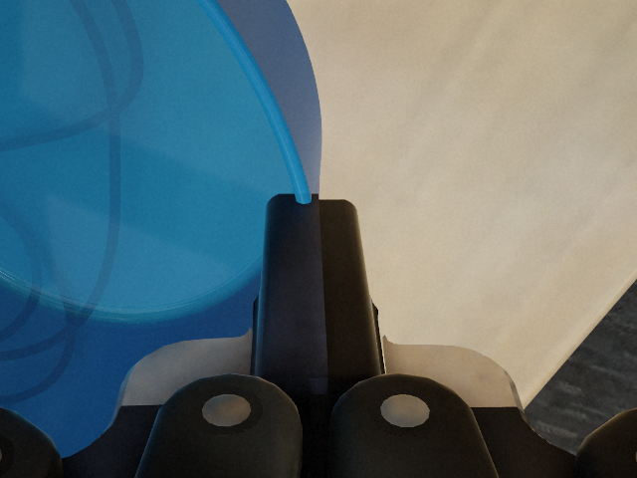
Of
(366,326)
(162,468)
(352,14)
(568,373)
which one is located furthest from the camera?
(568,373)

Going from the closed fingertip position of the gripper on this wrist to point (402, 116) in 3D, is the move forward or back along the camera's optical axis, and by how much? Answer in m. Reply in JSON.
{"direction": "forward", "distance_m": 0.172}

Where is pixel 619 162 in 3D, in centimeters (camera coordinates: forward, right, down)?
(28.1, 9.5, -2.4)

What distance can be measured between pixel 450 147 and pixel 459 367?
0.212 meters

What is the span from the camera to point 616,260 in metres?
0.298

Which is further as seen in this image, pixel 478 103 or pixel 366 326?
pixel 478 103

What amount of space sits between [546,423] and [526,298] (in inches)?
51.79

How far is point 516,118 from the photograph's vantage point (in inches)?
11.03

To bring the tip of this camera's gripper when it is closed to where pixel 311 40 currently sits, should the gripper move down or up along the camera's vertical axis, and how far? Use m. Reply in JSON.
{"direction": "up", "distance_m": 0.067}

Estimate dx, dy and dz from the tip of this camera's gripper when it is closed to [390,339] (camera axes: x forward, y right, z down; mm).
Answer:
(218, 28, 34)

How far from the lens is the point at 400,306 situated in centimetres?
32.5

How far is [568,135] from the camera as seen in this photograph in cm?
28.0

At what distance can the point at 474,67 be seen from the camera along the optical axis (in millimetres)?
275

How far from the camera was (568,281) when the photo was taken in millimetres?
306

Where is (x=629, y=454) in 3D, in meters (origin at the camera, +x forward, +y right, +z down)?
(0.066, 0.023, 0.016)

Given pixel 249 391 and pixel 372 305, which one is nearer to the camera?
pixel 249 391

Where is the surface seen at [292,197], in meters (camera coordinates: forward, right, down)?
(0.106, -0.003, -0.005)

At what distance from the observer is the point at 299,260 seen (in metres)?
0.094

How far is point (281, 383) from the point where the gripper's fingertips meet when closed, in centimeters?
3.9

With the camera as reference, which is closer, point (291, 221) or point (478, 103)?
point (291, 221)

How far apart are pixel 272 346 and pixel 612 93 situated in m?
0.218

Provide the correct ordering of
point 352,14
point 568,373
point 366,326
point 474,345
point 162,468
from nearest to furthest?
point 162,468 → point 366,326 → point 352,14 → point 474,345 → point 568,373

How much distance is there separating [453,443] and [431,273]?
0.250 metres

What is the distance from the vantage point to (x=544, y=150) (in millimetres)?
284

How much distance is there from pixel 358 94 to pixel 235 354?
211 millimetres

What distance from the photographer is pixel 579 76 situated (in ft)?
0.885

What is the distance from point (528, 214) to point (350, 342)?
0.225 metres
